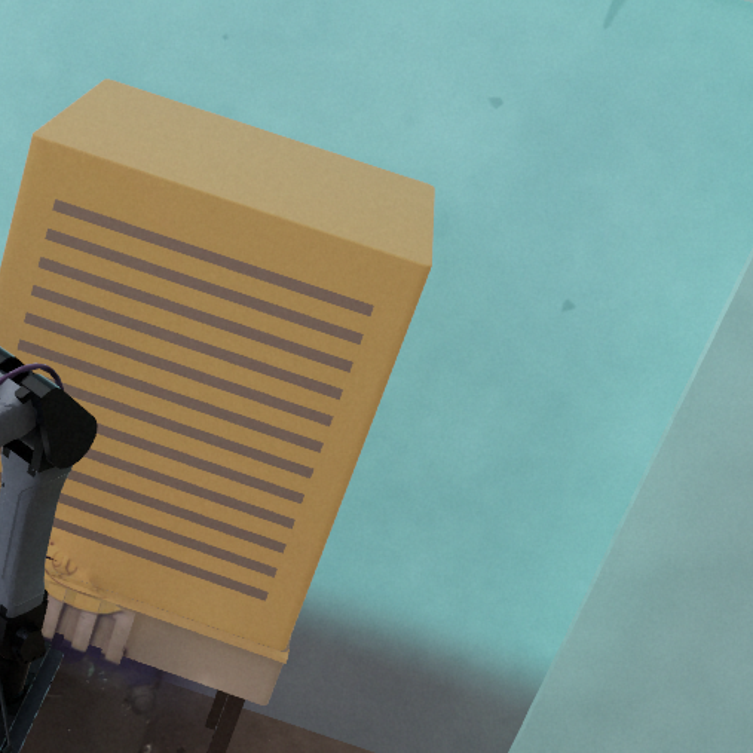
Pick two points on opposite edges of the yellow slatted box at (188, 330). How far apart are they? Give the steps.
Physical size ≈ 94.1 cm
Edges: (83, 653), (256, 127)
Apparent size = √((256 - 83)² + (653 - 127)²) = 554 px
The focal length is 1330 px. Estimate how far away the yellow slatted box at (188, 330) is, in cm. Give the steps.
Distance = focal length × physical size / apparent size = 1330 × 94.1 / 554 = 225.9 cm
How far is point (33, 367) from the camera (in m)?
1.309
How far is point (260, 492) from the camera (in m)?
2.109
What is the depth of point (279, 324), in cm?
200.4
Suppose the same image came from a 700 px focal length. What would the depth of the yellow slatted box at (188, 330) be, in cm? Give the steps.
Distance = focal length × physical size / apparent size = 700 × 94.1 / 554 = 118.9 cm
